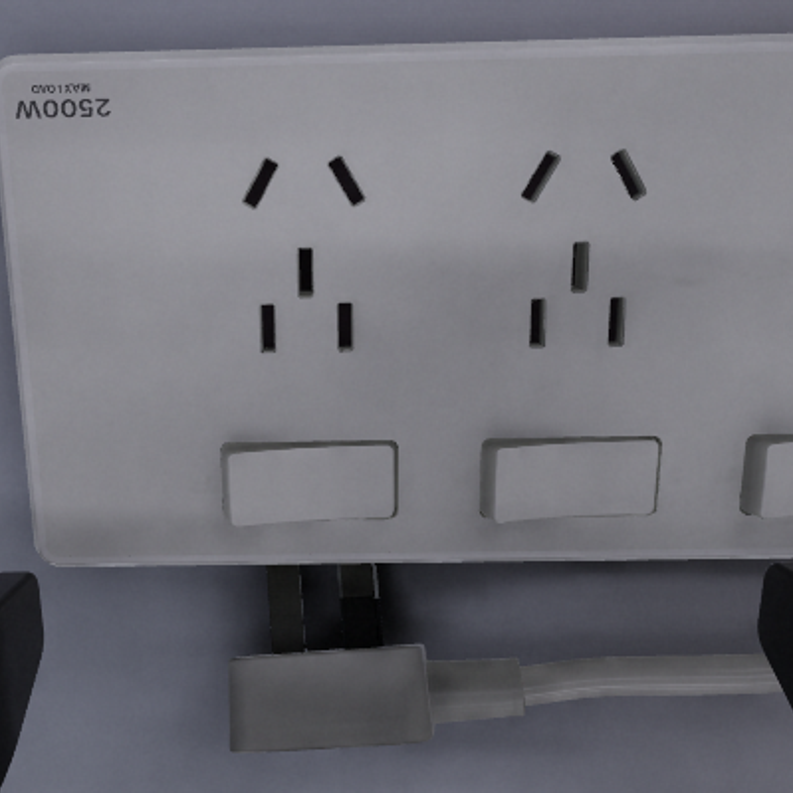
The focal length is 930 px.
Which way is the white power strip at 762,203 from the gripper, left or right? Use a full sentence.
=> To line up with the white power strip at 762,203, the gripper must shift right.
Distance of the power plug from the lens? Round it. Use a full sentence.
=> The power plug appears at a camera distance of 16 centimetres.
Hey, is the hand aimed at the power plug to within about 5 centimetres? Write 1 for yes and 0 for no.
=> 1
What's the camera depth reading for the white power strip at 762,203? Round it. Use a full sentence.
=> The distance from the camera to the white power strip at 762,203 is 14 centimetres.
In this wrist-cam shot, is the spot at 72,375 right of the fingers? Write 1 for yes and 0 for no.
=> 0
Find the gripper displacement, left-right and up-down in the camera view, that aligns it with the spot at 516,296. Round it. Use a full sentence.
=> The horizontal and vertical correction to target the spot at 516,296 is 2 centimetres right and 3 centimetres up.
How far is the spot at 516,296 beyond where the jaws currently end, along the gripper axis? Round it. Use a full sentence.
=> Moving straight along its axis, the tool tip reaches the level of the spot at 516,296 after 5 centimetres.
